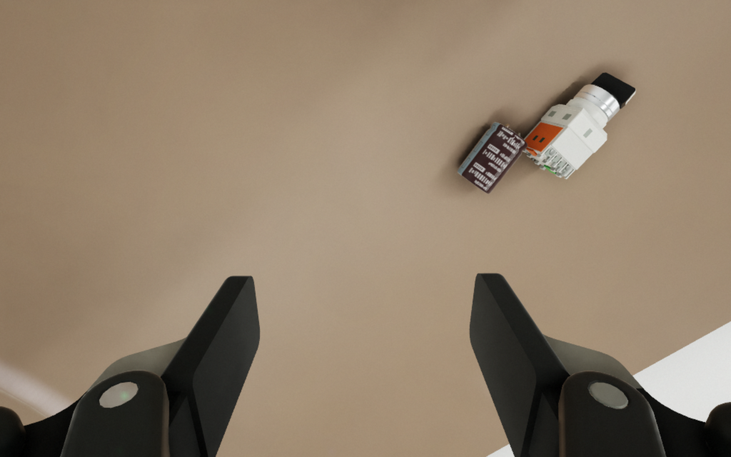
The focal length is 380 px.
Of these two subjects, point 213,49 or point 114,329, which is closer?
point 213,49

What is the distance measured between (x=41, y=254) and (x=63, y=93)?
0.13m

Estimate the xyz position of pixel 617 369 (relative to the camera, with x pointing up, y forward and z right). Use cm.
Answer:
(-2.5, 6.9, 4.5)

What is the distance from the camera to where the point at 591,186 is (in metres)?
0.31

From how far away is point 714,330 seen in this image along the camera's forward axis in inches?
14.16

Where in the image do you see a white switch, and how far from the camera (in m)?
(583, 126), 0.254 m

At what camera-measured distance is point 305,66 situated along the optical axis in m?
0.27

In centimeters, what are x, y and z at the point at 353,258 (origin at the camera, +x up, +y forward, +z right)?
(-2.5, 32.1, -1.0)

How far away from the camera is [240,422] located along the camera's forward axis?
1.238ft

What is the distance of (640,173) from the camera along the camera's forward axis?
0.30 metres

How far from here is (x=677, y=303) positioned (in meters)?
0.35

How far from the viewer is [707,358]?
0.37m

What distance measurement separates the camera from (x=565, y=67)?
27.6cm

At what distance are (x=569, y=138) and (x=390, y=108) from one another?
12.4 cm

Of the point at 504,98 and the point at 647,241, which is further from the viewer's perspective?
the point at 647,241

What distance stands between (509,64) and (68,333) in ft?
1.39

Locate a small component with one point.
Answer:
(490, 173)

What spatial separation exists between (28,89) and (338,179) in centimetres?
22.6

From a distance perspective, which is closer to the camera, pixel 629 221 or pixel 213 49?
pixel 213 49
